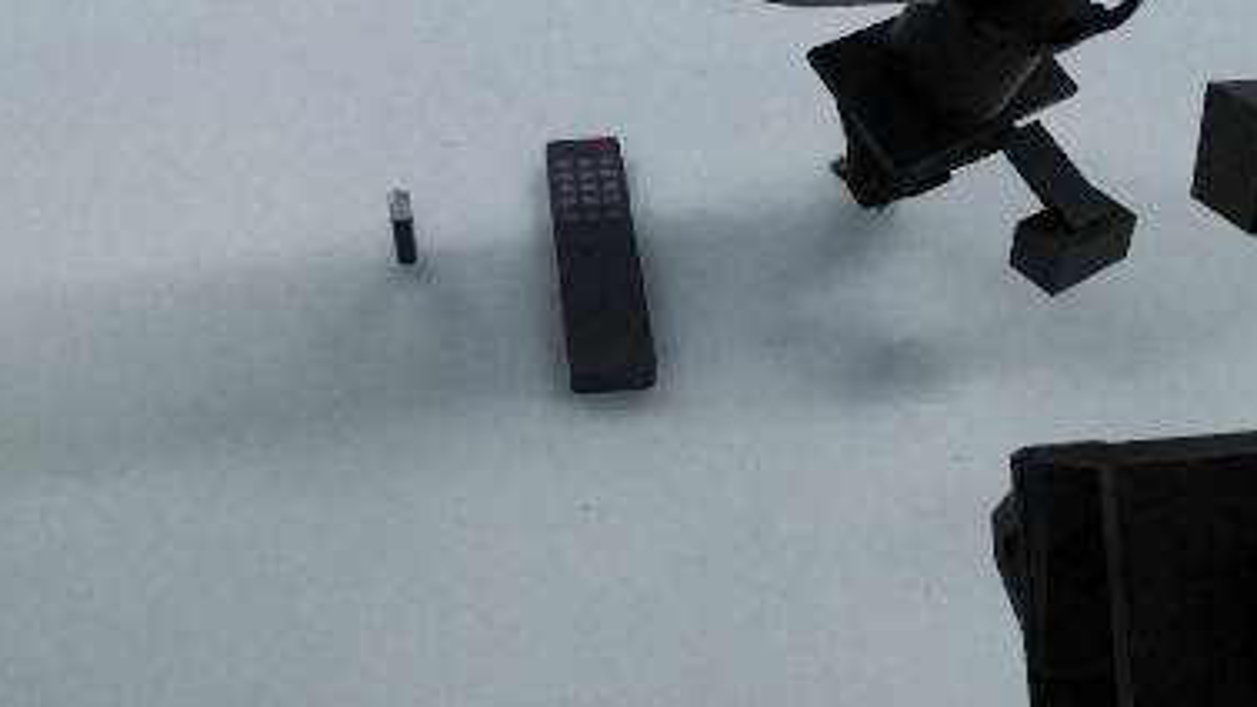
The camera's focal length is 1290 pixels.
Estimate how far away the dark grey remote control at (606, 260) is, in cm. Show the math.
Physical size ≈ 3.8 cm
Opposite edges: (557, 266), (639, 257)
Size in pixels = √((639 - 557)² + (266 - 257)²) = 82 px
Distance from the camera = focal length · physical size / size in pixels = 1290 · 3.8 / 82 = 59.8 cm
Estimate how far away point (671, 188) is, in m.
0.65
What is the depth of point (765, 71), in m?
0.71
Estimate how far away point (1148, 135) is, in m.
0.68
